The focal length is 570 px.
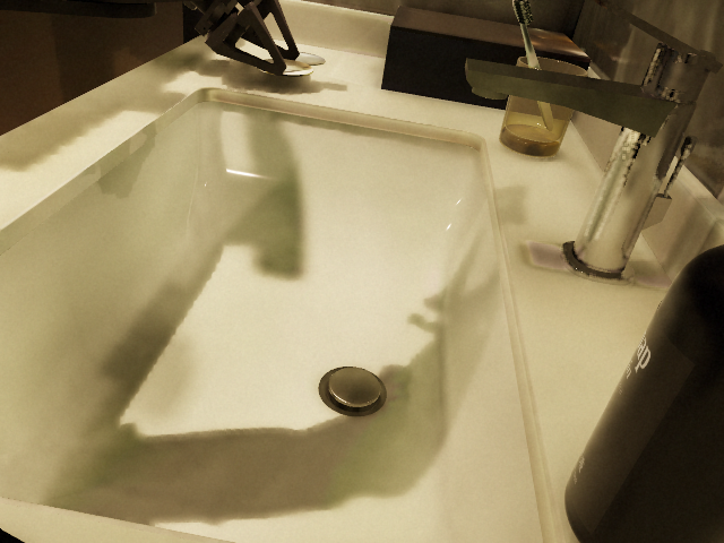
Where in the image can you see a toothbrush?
(523,8)

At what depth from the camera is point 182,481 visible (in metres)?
0.398

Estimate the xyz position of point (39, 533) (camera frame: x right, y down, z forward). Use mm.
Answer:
(-115, 93, 202)

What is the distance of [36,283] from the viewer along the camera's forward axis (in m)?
0.401

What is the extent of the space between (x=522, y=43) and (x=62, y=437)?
0.667 meters

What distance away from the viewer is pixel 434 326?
0.586 metres

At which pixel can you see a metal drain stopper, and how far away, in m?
(356, 385), 0.516 m

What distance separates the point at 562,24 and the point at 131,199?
2.269 feet

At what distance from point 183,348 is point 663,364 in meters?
0.419

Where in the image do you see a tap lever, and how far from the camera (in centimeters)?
(671, 40), 32.8 centimeters

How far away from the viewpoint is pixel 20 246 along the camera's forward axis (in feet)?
1.265

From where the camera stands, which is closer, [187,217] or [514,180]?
[514,180]

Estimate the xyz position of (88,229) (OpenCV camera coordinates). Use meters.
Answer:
(-0.221, -0.034, 0.460)

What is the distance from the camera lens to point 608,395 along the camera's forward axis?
306mm

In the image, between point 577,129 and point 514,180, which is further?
point 577,129

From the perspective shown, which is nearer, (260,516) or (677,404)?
(677,404)

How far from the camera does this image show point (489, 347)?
0.463 metres

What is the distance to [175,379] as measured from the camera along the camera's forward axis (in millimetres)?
479

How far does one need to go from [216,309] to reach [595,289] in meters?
0.351

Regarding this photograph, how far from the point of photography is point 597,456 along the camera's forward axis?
214 millimetres
